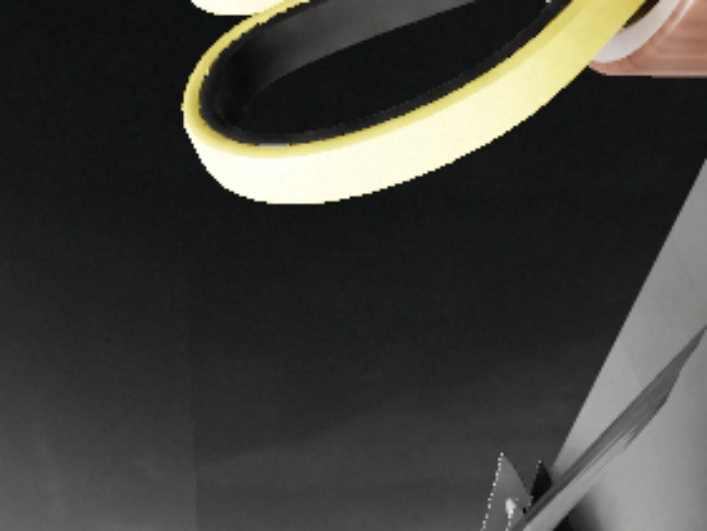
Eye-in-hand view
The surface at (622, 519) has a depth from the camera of 387 mm.
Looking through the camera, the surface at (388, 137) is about 132 mm away.
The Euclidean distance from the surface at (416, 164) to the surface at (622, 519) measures 297 mm.
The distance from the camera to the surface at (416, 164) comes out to 136 mm.
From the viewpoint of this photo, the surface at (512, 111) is 137 mm away.
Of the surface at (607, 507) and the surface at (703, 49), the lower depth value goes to the surface at (703, 49).
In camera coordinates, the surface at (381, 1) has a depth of 157 mm.
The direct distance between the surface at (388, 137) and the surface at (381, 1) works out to 35 mm.
